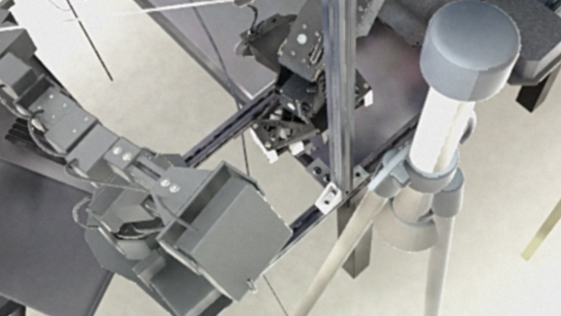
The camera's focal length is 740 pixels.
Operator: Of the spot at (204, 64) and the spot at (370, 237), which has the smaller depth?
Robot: Looks like the spot at (204, 64).
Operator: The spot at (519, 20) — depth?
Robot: About 0.980m.
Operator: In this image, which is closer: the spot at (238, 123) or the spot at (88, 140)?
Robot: The spot at (88, 140) is closer.
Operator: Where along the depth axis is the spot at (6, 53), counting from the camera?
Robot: Maybe 0.762m.
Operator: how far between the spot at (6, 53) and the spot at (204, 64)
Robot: I'd say 0.366m.
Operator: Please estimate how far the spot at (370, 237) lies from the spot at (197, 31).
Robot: ~0.604m
